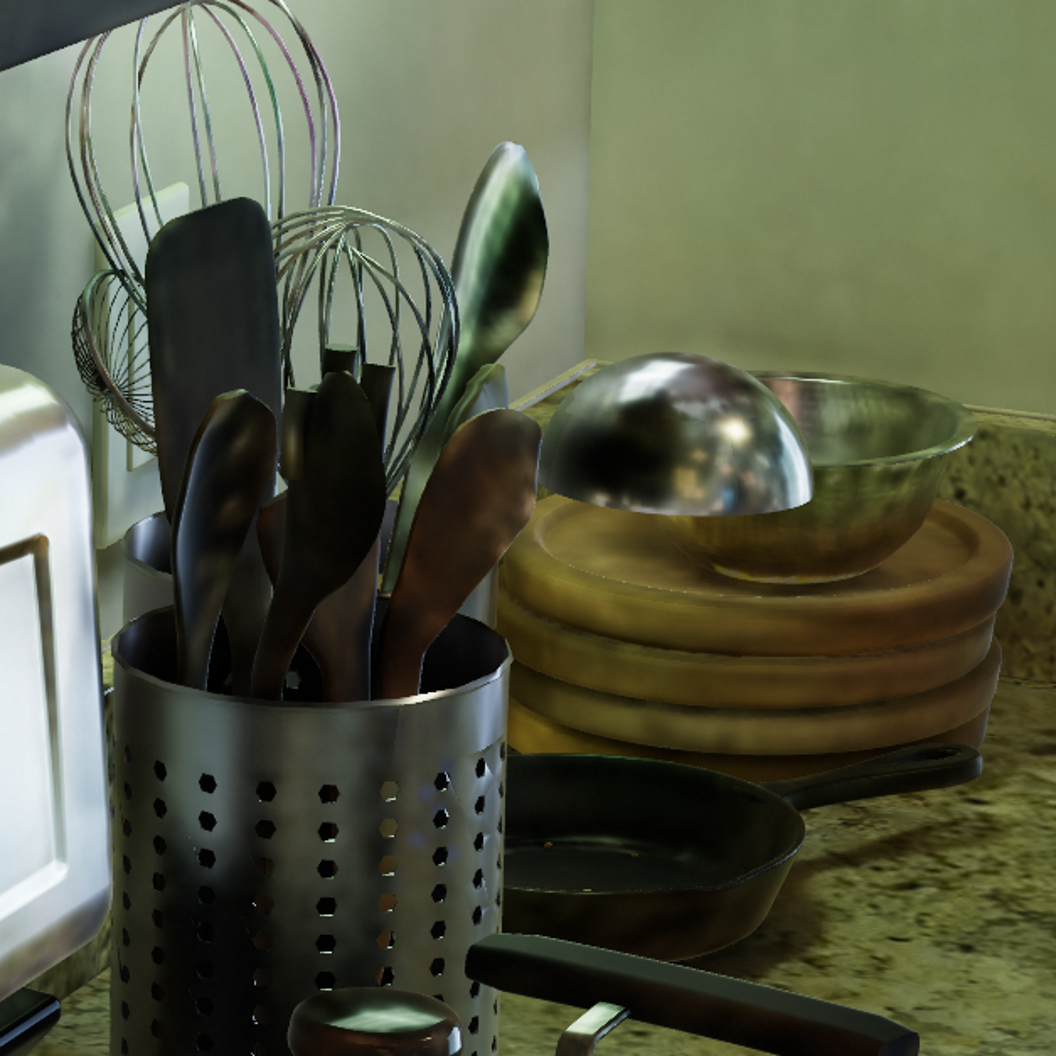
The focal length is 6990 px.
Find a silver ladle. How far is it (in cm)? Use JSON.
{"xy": [736, 447], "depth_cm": 218.1}
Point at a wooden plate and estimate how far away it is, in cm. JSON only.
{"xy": [842, 688], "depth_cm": 254.9}
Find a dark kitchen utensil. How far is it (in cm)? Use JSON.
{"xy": [341, 410], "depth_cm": 197.5}
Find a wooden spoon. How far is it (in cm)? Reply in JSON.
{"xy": [462, 480], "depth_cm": 215.9}
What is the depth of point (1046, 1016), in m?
2.35
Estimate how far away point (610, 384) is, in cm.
219.8
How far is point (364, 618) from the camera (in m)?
2.13
